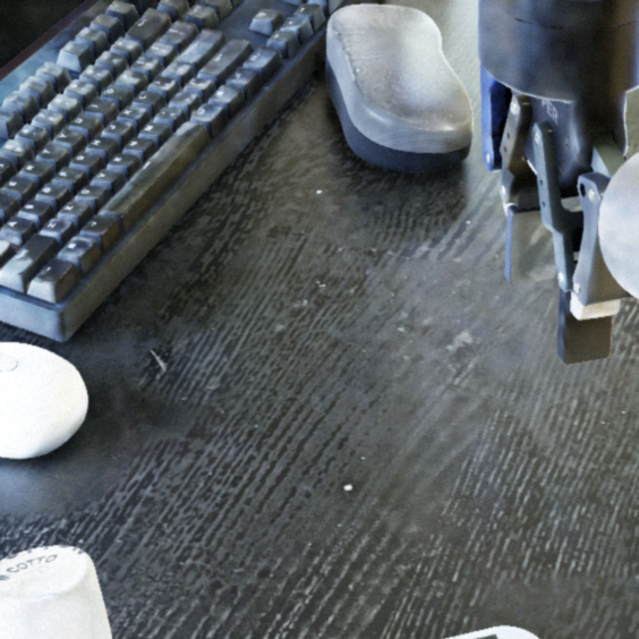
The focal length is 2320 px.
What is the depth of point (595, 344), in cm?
95.9
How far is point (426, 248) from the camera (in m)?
1.311
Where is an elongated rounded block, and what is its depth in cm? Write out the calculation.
Location: (417, 98)
Opposite edges: (336, 109), (450, 67)
Apparent span = sqrt((450 - 336)**2 + (109 - 67)**2) = 121 px
Real span ~ 7.5 cm
Depth = focal length * real span / apparent span = 2320 * 7.5 / 121 = 143.8 cm
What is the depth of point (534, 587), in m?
1.077
